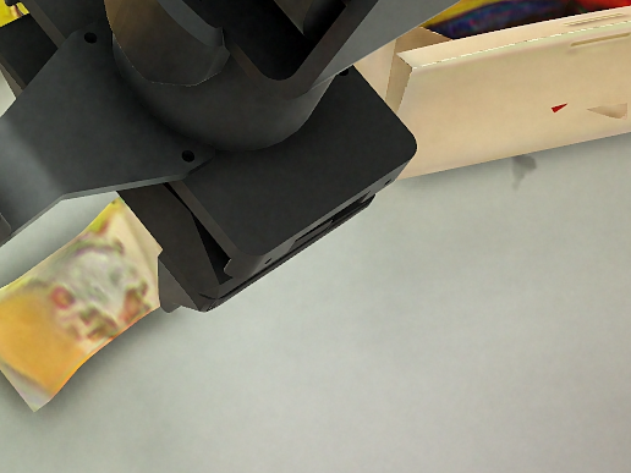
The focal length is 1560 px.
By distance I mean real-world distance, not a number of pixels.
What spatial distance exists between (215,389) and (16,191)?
158 mm

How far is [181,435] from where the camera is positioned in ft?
1.655

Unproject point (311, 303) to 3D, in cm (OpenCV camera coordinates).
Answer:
(-0.1, 2.3, 52.4)

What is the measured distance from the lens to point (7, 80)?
1.423ft

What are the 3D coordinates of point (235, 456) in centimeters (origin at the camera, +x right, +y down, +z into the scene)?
(-2.6, 7.1, 50.5)

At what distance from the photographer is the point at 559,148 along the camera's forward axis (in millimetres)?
554

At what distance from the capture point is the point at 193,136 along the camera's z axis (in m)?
0.390

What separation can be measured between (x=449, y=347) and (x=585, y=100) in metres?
0.094

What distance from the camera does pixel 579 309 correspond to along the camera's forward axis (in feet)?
1.761

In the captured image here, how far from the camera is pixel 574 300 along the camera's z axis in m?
0.537

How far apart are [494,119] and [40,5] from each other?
0.177m

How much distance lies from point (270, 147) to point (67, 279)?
128 mm

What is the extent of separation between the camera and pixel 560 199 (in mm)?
548

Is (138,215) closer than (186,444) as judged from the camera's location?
Yes

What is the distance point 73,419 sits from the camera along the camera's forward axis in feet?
1.644

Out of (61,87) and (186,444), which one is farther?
(186,444)
